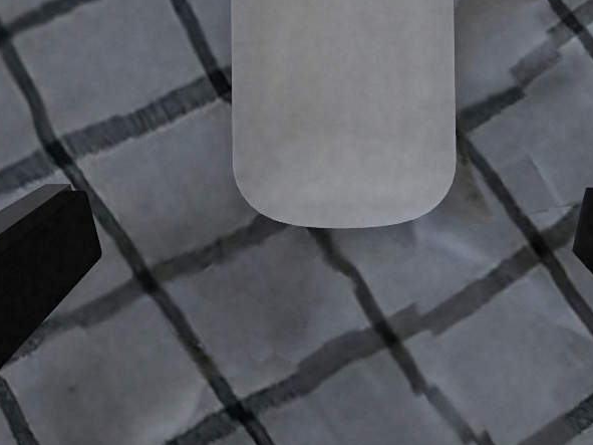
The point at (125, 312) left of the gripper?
Yes

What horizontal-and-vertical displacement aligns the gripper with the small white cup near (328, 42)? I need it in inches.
Left: 0.1 in, then up: 1.0 in

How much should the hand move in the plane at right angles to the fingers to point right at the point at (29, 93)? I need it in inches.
Left: 4.4 in, then up: 0.1 in

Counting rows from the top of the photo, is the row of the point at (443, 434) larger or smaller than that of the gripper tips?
Larger

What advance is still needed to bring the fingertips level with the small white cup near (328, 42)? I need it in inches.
Approx. 1.8 in

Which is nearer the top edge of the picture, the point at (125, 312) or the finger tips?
The finger tips

